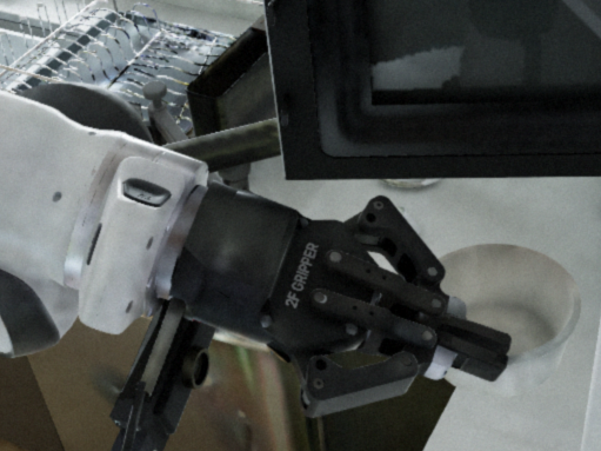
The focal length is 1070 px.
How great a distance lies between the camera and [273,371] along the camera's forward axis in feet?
5.329

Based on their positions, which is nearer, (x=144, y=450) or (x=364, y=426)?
(x=144, y=450)

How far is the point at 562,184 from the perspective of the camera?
1635mm

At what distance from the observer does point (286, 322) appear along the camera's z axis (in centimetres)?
54.3

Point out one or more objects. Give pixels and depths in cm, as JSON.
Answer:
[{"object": "dish drying rack", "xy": [158, 50], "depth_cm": 191.4}]

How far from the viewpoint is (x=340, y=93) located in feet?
2.631

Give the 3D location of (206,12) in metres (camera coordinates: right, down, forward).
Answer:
(-0.187, -0.423, 2.115)

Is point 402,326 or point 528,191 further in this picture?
point 528,191

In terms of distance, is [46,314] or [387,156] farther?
[387,156]

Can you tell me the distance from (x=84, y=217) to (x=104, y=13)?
1.698 m

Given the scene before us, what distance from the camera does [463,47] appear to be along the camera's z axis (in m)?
0.791

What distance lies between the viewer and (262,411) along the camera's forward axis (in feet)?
5.630

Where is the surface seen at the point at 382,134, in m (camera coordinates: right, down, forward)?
(0.063, -0.070, 0.826)

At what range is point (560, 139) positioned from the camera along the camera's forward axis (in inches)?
31.77

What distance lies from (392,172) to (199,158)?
1.096 feet

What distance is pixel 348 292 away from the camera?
55.7 cm

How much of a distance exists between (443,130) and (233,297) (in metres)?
0.335

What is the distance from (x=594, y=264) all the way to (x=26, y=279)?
3.549ft
